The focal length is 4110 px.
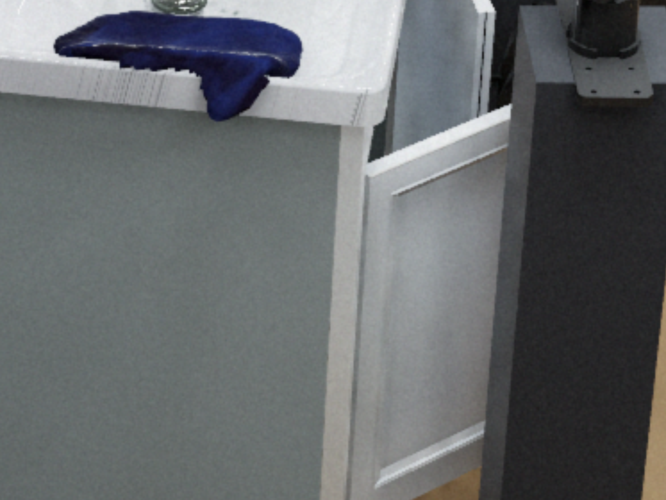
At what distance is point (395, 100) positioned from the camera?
456.7 centimetres

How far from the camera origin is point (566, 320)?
3.907 meters

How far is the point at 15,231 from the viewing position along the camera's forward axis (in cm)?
390.4

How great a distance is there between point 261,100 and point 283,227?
153 millimetres

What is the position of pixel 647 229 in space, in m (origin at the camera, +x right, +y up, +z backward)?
(0.295, 0.019, -3.855)

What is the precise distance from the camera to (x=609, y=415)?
397.2 centimetres

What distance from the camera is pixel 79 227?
12.776 feet

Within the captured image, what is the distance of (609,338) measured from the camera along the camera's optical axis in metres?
3.922

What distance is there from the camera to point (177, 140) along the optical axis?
3.828 m

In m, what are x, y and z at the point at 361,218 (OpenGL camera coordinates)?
(0.027, 0.030, -3.898)

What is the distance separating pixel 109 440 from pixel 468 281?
1.277 ft

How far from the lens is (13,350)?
3.982 metres
